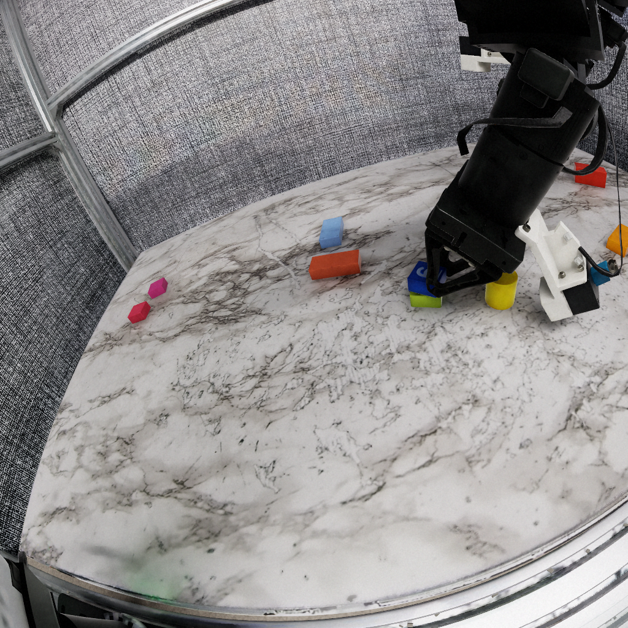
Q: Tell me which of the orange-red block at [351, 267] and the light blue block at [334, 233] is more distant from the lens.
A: the light blue block
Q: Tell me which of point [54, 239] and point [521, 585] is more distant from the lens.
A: point [54, 239]
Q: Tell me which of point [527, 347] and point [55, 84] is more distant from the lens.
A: point [55, 84]
